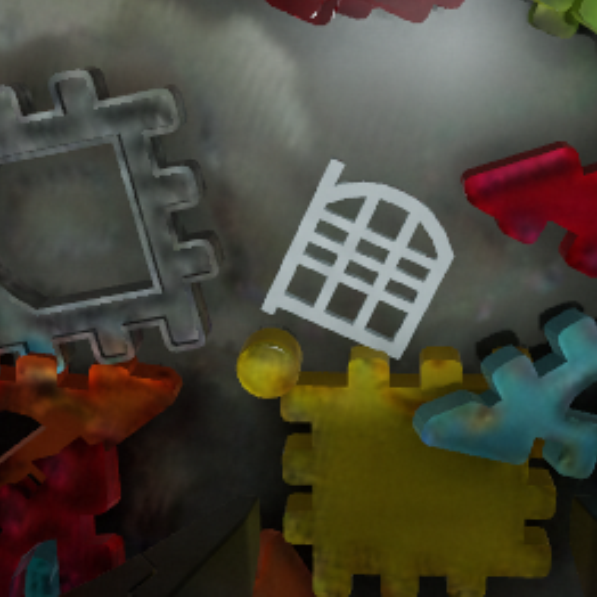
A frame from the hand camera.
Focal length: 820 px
Given the spot at x=62, y=181 and the orange triangular tile seen at x=85, y=409, the closer one to the gripper is the orange triangular tile seen at x=85, y=409.
The alignment correction needed for the spot at x=110, y=194 in the tool frame is 2.3 inches to the left and 2.3 inches up.
For the fingertips to be even with the spot at x=110, y=194, the arm must advance 0.5 inches.
